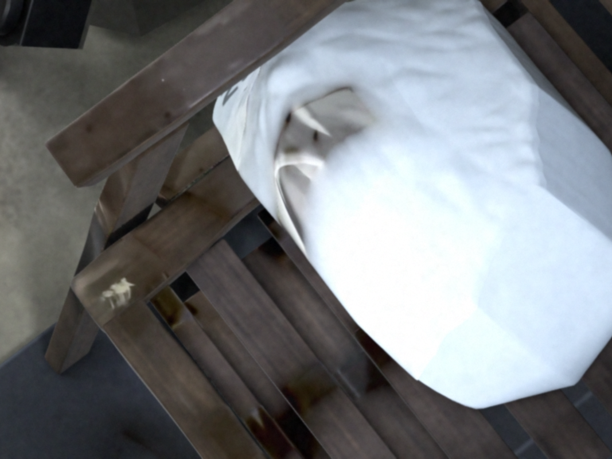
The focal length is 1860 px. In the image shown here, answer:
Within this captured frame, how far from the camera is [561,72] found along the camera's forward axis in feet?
5.78

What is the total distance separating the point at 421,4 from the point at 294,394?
37.3 cm

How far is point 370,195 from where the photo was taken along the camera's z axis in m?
1.60

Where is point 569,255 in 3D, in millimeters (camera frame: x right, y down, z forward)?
(233, 23, 1648)

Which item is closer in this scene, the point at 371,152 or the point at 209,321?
the point at 371,152

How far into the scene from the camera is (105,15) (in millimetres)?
2176

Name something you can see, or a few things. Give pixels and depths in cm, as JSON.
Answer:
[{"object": "white sack", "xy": [512, 198], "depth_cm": 161.8}]

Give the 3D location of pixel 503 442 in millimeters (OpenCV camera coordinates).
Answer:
(178, 191, 1673)

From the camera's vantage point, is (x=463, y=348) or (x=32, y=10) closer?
(x=463, y=348)

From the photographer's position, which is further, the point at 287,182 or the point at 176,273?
the point at 176,273

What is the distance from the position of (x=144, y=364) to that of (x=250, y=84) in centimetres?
27.0

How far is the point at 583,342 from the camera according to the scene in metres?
1.67

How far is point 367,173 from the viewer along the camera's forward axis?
1604mm

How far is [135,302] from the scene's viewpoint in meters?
1.69

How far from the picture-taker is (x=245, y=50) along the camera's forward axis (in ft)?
5.15

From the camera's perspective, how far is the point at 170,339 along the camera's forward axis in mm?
1684

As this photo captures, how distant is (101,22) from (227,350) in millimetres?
631

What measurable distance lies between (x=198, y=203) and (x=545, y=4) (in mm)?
386
